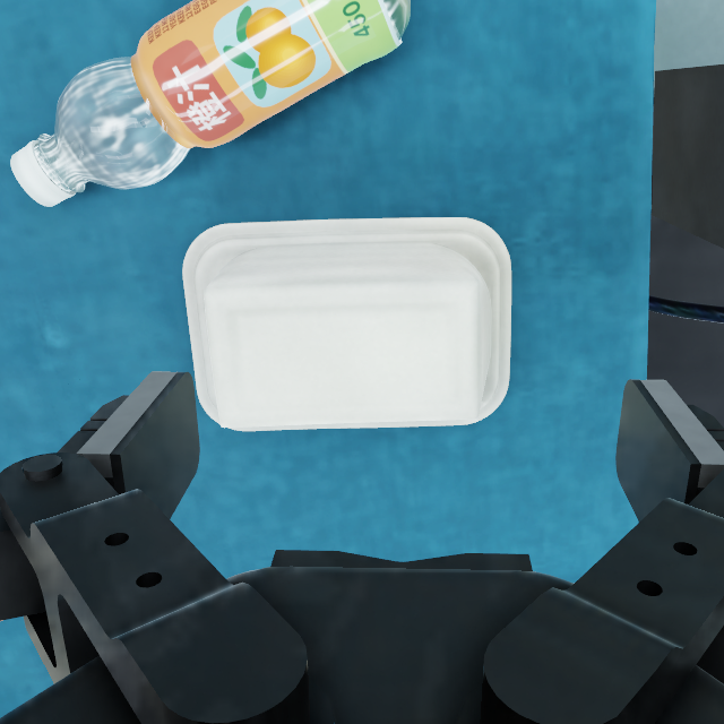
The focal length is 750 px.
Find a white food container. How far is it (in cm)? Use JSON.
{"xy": [320, 303], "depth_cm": 37.8}
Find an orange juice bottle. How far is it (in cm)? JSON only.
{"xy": [123, 115], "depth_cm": 33.8}
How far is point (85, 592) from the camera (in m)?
0.072
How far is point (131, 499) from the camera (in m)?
0.088
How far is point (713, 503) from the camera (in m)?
0.099
